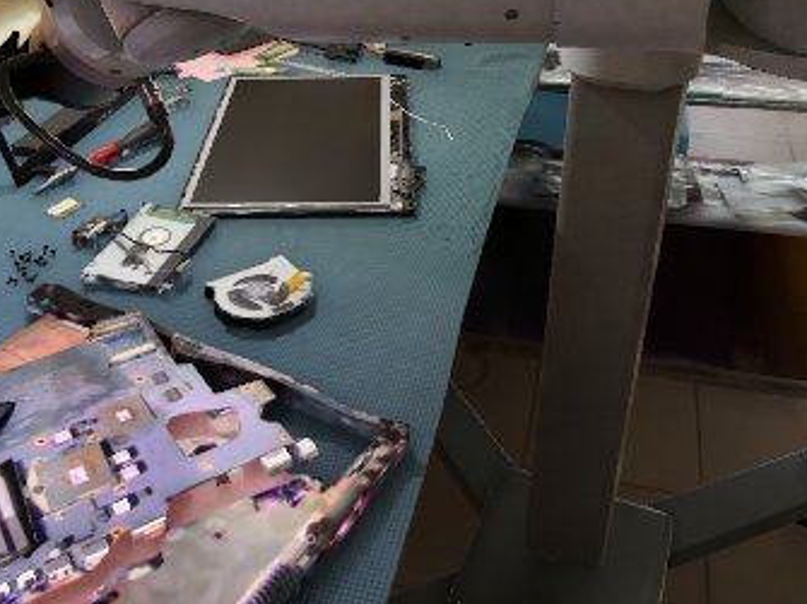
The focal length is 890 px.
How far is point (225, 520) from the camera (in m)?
0.501
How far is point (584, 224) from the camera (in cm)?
89.3
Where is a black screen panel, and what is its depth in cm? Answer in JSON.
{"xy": [261, 140], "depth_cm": 93.0}
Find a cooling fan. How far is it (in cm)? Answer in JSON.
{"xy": [249, 304], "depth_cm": 67.8}
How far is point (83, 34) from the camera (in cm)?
47.3
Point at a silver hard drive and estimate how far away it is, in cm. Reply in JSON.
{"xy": [145, 227], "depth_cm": 77.9}
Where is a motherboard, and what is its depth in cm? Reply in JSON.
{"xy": [22, 443], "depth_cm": 53.9}
